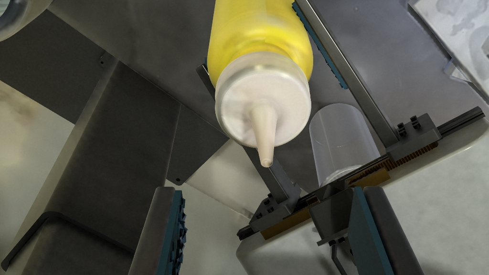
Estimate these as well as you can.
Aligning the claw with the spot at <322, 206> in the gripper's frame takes 29 millimeters right and 40 millimeters down.
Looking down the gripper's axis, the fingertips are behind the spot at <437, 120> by 333 millimeters.
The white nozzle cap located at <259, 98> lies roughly 59 millimeters from the fingertips.
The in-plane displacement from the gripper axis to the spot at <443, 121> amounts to 217 millimeters right and 145 millimeters down.
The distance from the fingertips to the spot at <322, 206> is 71 millimeters.
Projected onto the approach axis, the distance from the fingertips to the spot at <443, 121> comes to 333 millimeters.
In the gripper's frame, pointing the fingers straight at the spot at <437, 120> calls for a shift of 210 millimeters right and 143 millimeters down.
